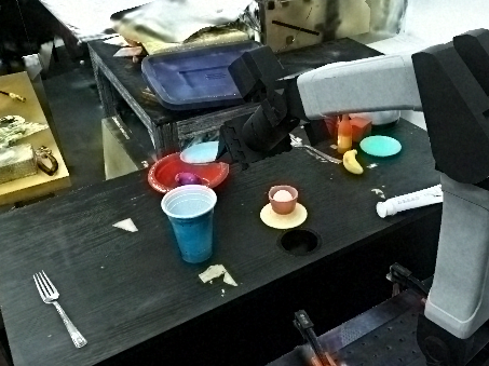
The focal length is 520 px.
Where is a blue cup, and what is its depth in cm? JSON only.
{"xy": [188, 232], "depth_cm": 91.2}
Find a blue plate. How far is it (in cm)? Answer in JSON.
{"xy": [211, 148], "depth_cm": 94.5}
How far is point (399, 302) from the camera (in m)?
0.848
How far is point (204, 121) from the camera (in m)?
1.334
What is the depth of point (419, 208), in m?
1.072
